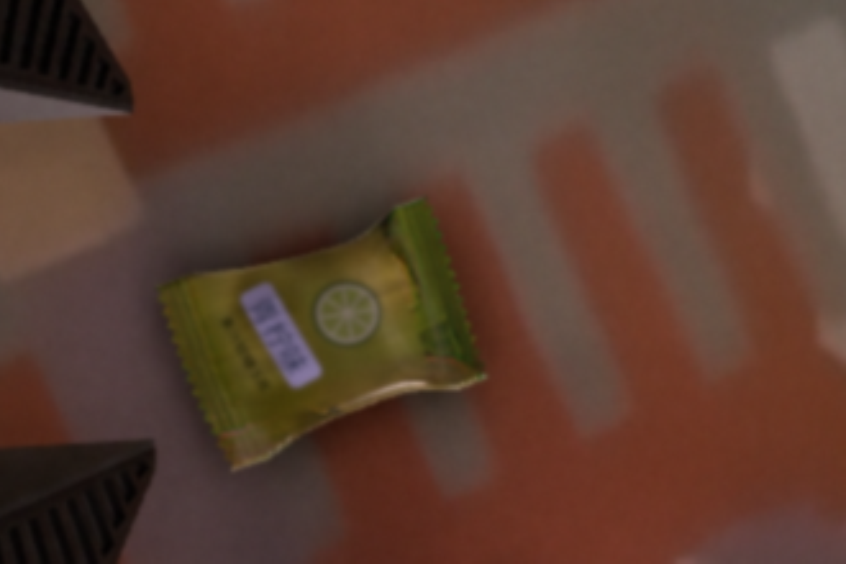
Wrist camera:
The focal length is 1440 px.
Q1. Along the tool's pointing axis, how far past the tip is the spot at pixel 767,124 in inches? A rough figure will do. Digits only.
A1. 2

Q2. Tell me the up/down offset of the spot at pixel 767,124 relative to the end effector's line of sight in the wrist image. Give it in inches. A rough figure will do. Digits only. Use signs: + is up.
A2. 1

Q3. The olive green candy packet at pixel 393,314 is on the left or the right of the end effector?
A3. right

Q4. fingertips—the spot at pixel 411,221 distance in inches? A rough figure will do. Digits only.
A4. 2

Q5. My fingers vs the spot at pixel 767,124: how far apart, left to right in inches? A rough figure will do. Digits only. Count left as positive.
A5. -4

